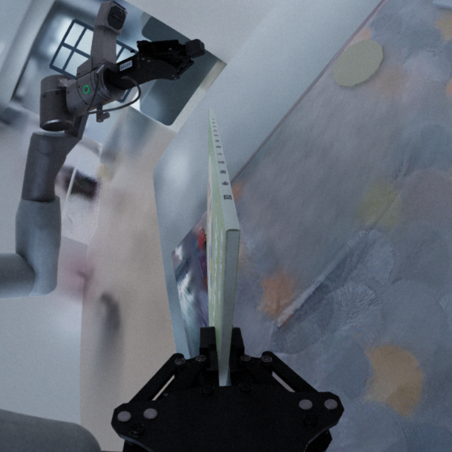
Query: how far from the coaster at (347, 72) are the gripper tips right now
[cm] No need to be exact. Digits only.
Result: 33
